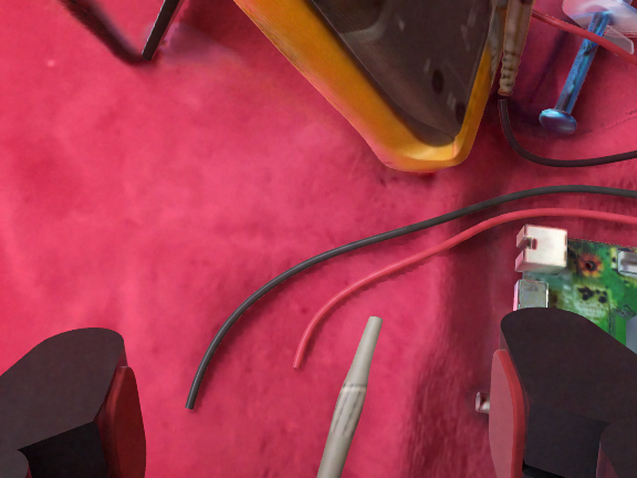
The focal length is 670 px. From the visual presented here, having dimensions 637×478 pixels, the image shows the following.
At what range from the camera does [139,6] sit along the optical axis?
0.986 ft

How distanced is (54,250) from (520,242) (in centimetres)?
18.0

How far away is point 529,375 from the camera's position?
16.0cm

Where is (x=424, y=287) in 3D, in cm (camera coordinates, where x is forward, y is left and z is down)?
(24.6, -3.9, 1.8)

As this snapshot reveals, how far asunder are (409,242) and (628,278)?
85 mm

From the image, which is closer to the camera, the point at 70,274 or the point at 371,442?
the point at 371,442

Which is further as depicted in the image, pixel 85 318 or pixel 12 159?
pixel 12 159

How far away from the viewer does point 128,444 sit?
0.555 feet

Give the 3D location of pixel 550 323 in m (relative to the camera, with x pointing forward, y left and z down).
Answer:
(0.183, -0.063, 0.023)

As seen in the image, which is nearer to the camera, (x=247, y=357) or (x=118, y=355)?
(x=118, y=355)

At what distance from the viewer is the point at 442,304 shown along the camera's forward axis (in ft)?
0.802

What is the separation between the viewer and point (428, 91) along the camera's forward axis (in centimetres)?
22.9

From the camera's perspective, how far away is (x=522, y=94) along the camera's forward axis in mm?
284

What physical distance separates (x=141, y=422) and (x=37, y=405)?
0.115 ft

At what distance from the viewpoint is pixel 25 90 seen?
0.941ft

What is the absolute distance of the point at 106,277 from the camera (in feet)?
0.846

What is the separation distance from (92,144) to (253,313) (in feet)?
0.323

